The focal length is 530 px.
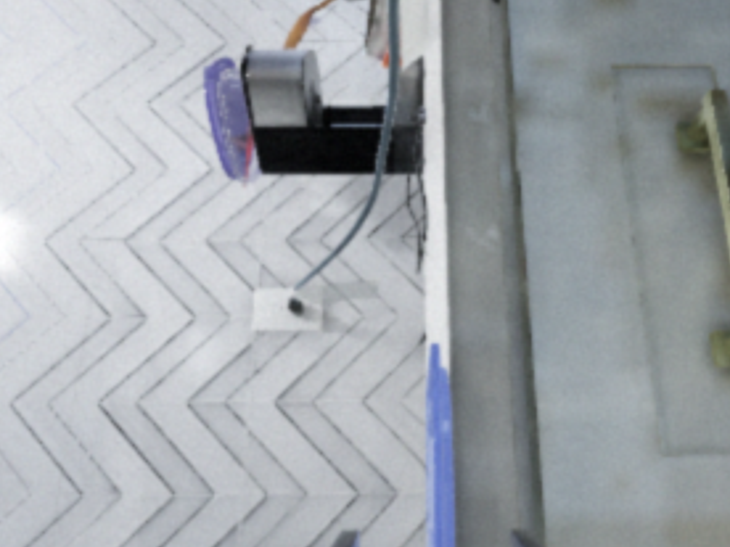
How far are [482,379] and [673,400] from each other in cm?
10.5

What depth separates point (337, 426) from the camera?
864 millimetres

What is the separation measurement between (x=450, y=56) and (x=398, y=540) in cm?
72.2

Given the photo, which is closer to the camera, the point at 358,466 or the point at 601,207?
the point at 601,207

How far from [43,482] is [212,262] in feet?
1.469

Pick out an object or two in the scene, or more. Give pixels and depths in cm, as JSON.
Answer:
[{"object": "cabinet drawer", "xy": [707, 268], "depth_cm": 27.7}, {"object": "purple container lid", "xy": [228, 109], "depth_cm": 82.2}, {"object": "blue plastic lid", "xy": [437, 410], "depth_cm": 21.8}]

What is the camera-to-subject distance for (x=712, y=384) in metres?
0.253

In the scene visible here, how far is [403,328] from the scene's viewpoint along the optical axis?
91.4cm

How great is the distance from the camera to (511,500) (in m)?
0.225

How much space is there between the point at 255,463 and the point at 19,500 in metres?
0.377

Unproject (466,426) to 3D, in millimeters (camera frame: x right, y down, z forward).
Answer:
(52, 75, 239)

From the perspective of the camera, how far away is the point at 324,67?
1.140 m

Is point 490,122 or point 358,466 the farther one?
point 358,466

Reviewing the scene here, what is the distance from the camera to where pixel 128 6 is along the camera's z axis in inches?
49.09

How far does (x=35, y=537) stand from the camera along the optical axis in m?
0.854

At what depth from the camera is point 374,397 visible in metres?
0.875

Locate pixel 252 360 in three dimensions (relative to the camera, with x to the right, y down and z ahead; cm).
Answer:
(-17.9, 16.1, 92.3)
